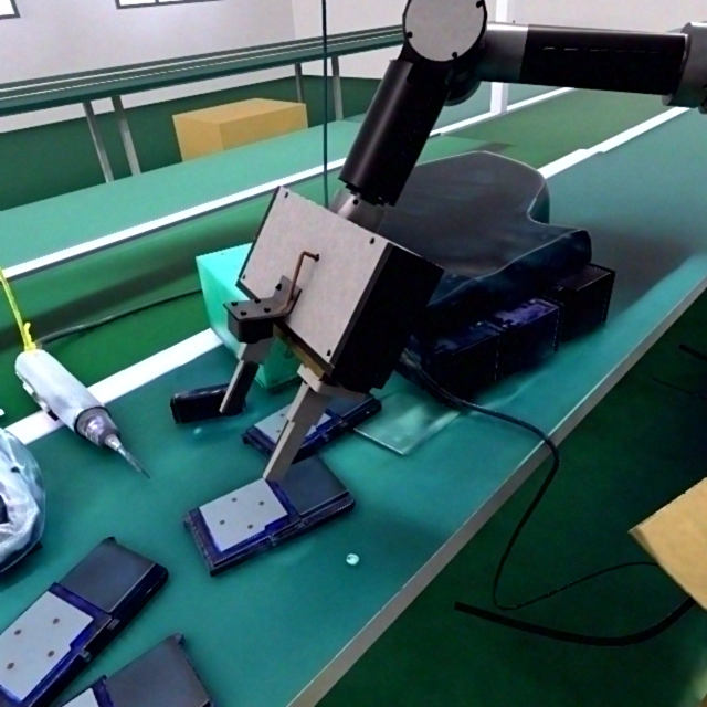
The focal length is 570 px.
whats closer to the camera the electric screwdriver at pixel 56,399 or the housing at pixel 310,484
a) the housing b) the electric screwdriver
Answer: a
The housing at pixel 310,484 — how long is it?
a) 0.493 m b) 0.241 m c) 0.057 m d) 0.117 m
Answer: d
